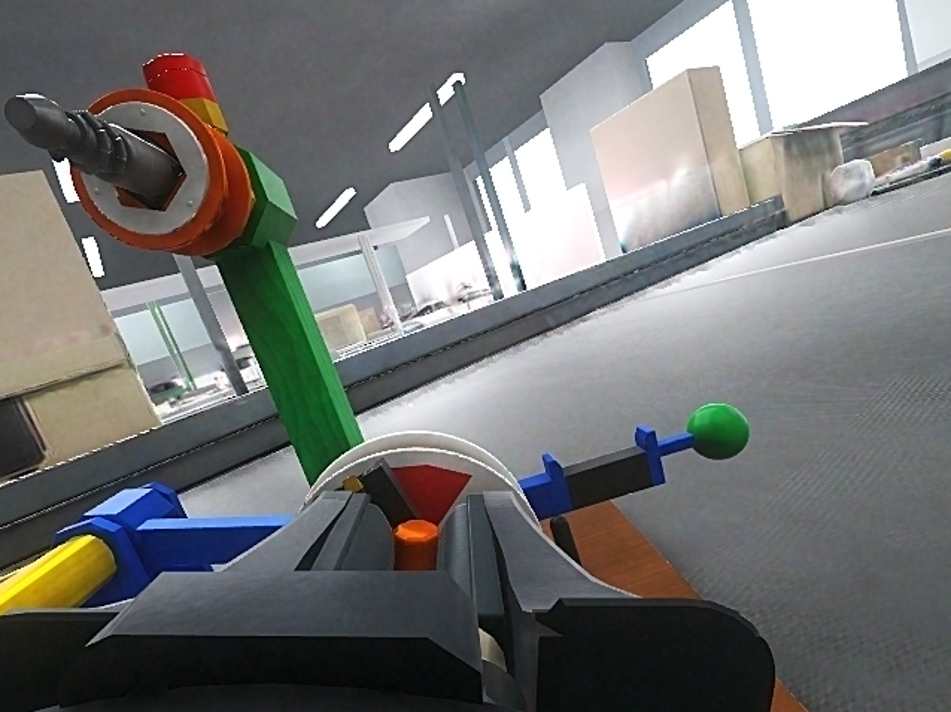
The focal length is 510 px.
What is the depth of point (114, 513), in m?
0.150
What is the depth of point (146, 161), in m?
0.103
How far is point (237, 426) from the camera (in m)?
0.663
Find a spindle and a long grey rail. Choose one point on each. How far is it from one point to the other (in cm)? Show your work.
Spindle: at (94, 142), depth ≈ 8.9 cm
Long grey rail: at (100, 472), depth ≈ 58.6 cm
Gap in the image plane ≈ 36.3 cm
Depth gap = 58.6 - 8.9 = 49.7 cm
Straight-line distance = sqrt(gap in the image plane^2 + depth gap^2) = sqrt(36.3^2 + 49.7^2) = 61.5 cm
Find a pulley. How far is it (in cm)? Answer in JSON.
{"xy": [194, 216], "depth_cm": 11.4}
